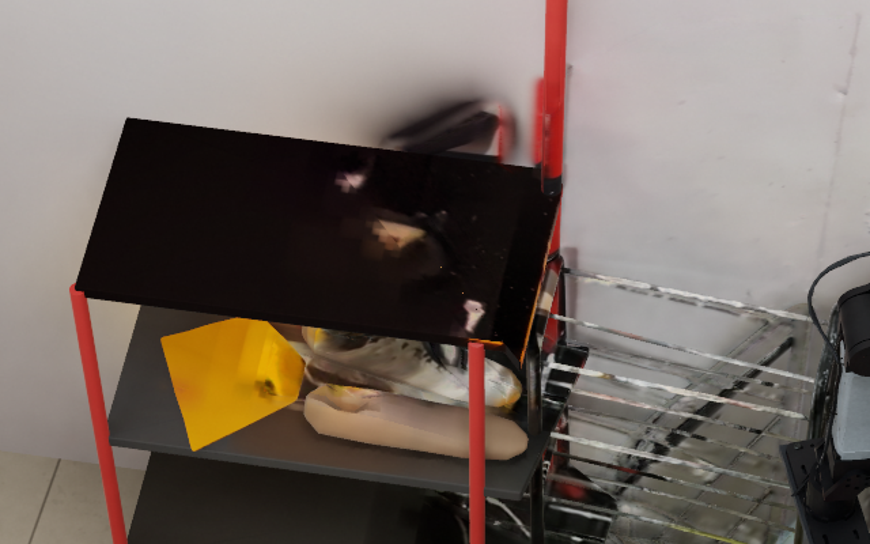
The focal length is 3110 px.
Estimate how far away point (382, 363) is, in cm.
444.0
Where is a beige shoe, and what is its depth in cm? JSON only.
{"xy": [378, 412], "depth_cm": 431.3}
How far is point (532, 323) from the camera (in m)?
4.283
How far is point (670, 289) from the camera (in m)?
4.351
